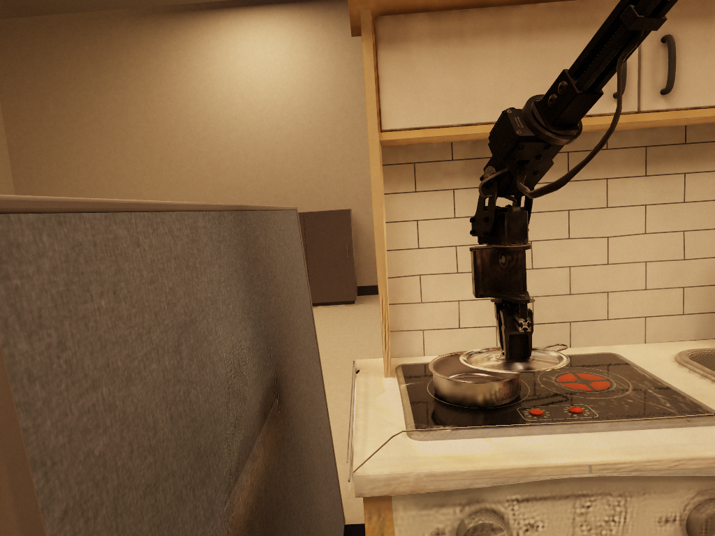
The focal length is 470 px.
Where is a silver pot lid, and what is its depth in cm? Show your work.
Pixel: (539, 358)
Endpoints: (459, 358), (569, 361)
Size in pixels = sqrt((569 - 459)^2 + (361 - 358)^2) = 110 px
True size: about 9.9 cm
Distance from the camera = focal length * true size / size in pixels = 470 * 9.9 / 110 = 42.3 cm
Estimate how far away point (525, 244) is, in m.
0.42
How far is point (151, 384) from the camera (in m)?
0.36
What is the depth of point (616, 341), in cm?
63.1
